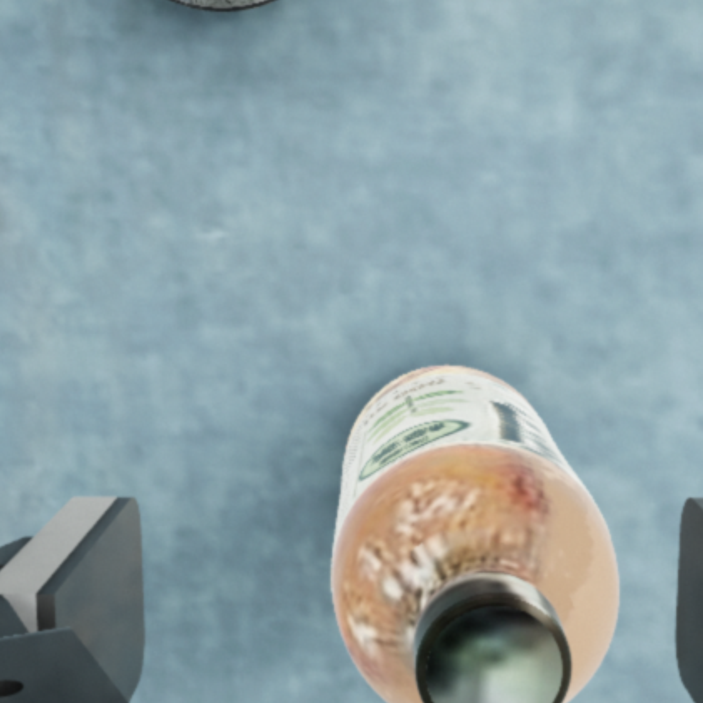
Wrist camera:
the surface at (244, 563) range from camera: 42.4 cm
range the surface at (17, 319) to the amber drink bottle at (470, 468): 20.3 cm
the amber drink bottle at (470, 468) observed depth: 26.8 cm
measured distance the surface at (665, 611) to the surface at (57, 605): 34.7 cm
extra depth of the surface at (665, 611) over the surface at (57, 605): 31.4 cm
range to the surface at (637, 334): 41.1 cm
camera range to the surface at (308, 288): 41.1 cm
